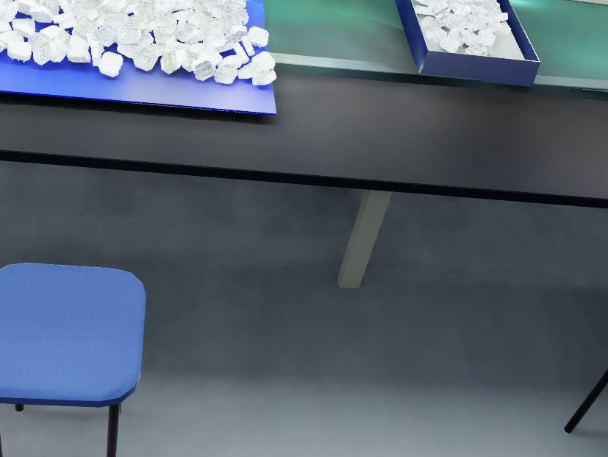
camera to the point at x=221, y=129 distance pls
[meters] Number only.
1.72
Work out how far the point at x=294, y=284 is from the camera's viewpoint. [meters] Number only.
2.44
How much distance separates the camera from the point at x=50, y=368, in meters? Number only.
1.54
